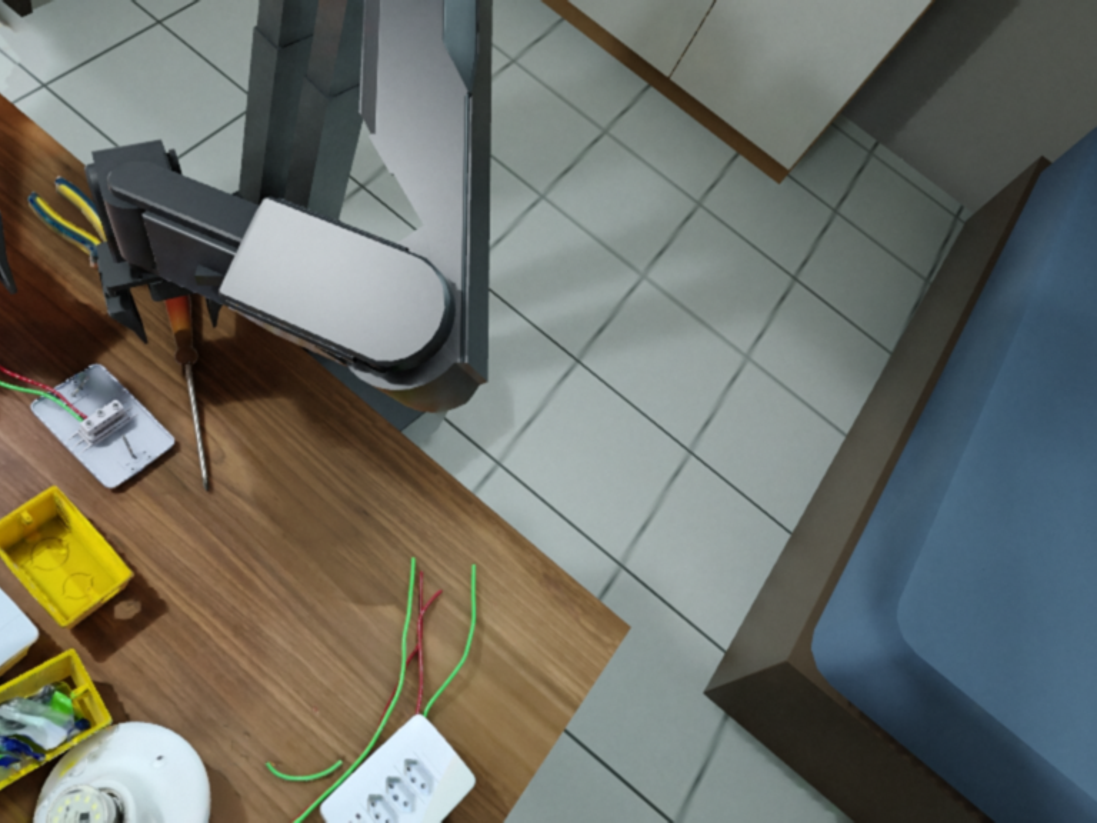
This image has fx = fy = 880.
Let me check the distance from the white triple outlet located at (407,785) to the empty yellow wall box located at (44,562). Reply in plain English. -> I get 15.2 inches.
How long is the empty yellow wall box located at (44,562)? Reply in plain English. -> Approximately 4.6 inches.
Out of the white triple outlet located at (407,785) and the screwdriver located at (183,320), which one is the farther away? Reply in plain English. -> That's the screwdriver.
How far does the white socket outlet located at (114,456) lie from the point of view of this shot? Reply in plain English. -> The white socket outlet located at (114,456) sits about 34.2 inches away.
